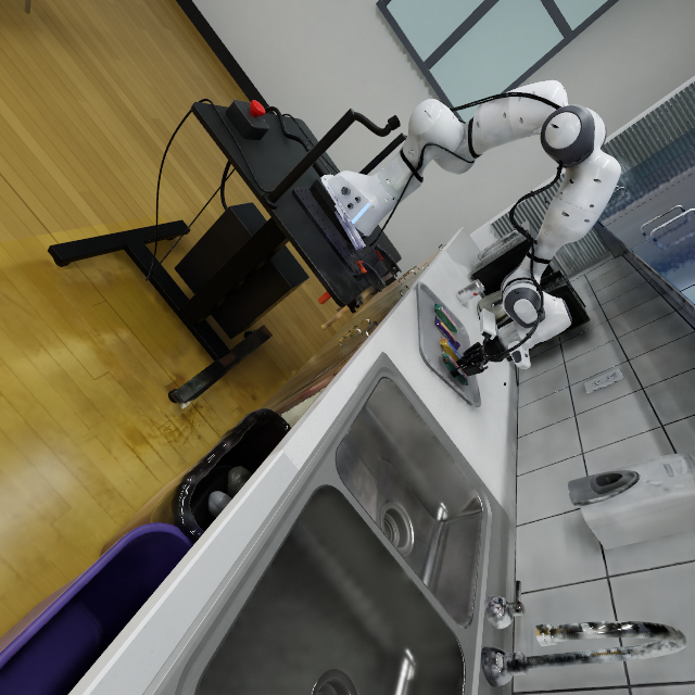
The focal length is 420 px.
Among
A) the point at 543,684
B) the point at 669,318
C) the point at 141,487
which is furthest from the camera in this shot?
the point at 669,318

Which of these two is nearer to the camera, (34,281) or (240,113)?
(240,113)

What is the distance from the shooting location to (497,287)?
2044 mm

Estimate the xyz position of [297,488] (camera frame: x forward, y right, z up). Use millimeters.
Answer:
(629, -75, -209)

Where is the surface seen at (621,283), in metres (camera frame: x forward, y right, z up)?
(1.993, 1.289, 0.299)

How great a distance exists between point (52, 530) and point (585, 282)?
253.1 centimetres

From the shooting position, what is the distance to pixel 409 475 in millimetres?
1087

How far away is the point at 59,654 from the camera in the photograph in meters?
0.984

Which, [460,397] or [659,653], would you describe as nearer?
[659,653]

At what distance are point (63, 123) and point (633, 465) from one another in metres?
2.343

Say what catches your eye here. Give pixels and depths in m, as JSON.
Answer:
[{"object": "tap spout", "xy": [573, 631], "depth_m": 0.526}]

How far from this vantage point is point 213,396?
5.477 ft

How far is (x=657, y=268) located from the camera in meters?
0.974

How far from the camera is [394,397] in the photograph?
40.85 inches

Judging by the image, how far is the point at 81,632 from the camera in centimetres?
103.3

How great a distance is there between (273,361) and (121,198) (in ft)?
3.151

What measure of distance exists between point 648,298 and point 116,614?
6.802 ft

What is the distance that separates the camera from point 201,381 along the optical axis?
1555 millimetres
